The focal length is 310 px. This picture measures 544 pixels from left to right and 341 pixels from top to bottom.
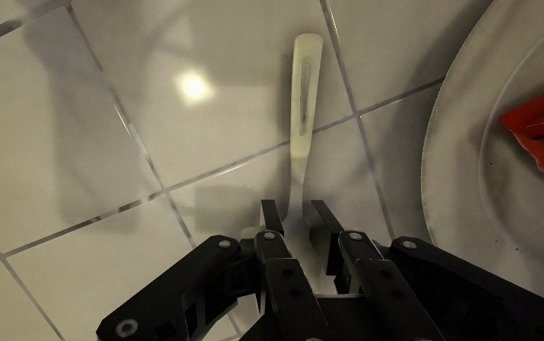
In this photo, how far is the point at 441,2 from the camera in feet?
0.523

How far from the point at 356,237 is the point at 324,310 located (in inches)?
1.64

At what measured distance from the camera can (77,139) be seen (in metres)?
0.156

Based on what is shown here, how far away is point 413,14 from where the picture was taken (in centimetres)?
15.9

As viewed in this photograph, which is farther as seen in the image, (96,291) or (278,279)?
(96,291)

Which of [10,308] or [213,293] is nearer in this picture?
[213,293]

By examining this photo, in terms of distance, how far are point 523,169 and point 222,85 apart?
16.3 centimetres

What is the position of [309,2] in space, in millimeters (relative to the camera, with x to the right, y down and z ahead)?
(16, -79, 152)

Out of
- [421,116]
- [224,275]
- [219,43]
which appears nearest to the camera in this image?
[224,275]

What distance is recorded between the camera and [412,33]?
16.2 centimetres

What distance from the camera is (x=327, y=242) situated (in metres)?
0.143

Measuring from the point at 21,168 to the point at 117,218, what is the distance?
0.058 meters

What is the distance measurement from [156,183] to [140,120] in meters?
0.036

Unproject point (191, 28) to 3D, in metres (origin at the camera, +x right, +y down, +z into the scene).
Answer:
(-0.040, -0.068, 0.148)

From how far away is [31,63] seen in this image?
0.469ft

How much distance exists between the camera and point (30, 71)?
14.4 cm

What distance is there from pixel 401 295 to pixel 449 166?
0.304 feet

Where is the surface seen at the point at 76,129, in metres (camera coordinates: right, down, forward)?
(-0.104, -0.022, 0.155)

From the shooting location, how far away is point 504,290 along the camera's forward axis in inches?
4.11

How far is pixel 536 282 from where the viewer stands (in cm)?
19.2

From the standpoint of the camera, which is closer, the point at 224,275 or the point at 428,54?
the point at 224,275

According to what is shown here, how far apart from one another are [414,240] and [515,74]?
9.7cm

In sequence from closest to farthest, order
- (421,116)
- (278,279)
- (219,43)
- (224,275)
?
(278,279) → (224,275) → (219,43) → (421,116)
